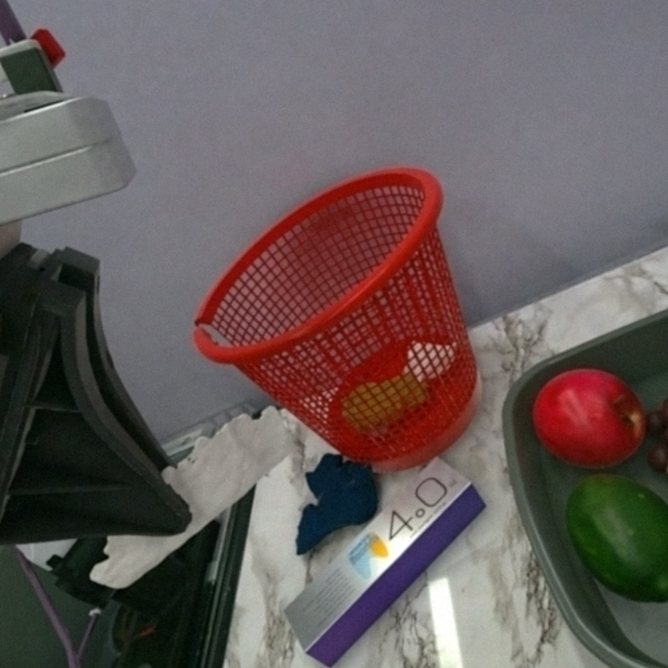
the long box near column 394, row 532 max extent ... 18.9 centimetres
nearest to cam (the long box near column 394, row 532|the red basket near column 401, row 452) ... The long box
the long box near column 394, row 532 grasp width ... 5.9 centimetres
